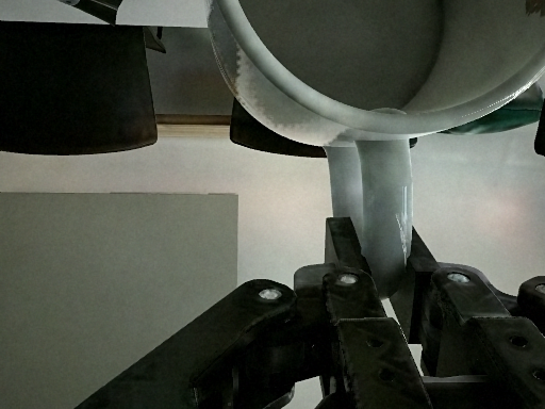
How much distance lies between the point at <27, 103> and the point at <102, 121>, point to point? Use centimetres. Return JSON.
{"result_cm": 17.7}
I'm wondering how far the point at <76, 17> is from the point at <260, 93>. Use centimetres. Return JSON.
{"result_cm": 31.4}
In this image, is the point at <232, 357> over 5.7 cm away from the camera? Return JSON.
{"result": true}
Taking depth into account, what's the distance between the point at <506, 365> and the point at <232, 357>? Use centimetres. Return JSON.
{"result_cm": 4.8}
